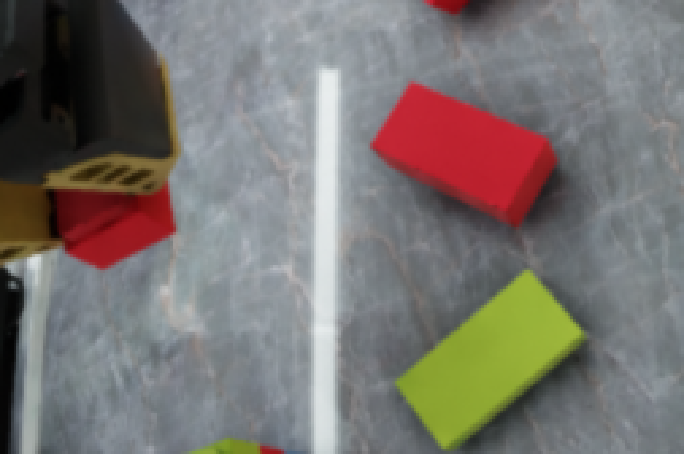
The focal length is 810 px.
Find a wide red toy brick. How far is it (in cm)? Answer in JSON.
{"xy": [512, 160], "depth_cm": 29.0}
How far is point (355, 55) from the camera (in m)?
0.359
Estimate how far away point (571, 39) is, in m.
0.323
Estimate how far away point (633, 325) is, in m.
0.282
